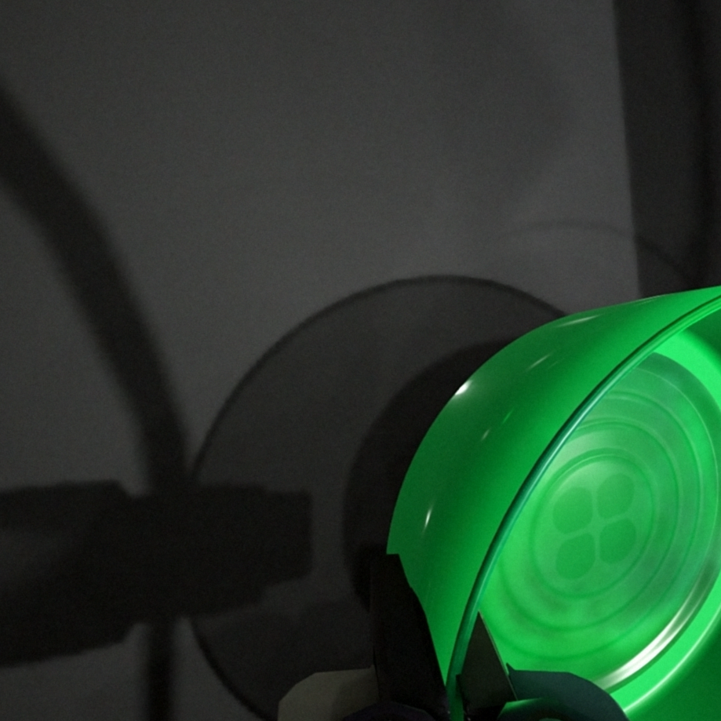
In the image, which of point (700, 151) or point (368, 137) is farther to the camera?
point (700, 151)

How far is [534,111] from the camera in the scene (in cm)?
13.6

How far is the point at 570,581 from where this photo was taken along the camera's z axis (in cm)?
12.7

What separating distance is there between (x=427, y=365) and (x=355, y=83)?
0.07 m

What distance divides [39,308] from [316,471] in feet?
0.22

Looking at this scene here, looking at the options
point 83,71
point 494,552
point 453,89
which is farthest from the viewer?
point 453,89

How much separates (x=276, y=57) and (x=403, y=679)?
0.377 ft

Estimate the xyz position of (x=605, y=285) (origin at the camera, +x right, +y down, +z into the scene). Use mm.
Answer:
(66, -20, 150)

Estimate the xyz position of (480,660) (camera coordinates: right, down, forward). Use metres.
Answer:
(0.015, 0.037, 0.069)

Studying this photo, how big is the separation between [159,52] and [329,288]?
0.190 feet

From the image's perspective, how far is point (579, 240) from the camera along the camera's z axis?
5.72 inches

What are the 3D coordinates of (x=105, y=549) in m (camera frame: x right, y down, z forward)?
(-0.054, 0.040, 0.116)

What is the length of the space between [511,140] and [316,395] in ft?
0.26

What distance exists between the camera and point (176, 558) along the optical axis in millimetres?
121

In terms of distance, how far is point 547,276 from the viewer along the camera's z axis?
14.3cm

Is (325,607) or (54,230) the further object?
(325,607)

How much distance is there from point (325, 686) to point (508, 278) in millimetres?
103

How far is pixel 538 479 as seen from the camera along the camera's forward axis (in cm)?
6.6

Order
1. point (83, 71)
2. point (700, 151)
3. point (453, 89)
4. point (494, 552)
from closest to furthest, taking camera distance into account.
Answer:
point (494, 552)
point (83, 71)
point (453, 89)
point (700, 151)

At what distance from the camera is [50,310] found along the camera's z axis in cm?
10.7

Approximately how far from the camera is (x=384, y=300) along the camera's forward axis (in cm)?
12.9

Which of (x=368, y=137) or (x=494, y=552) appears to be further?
(x=368, y=137)

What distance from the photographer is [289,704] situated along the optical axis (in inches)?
2.53
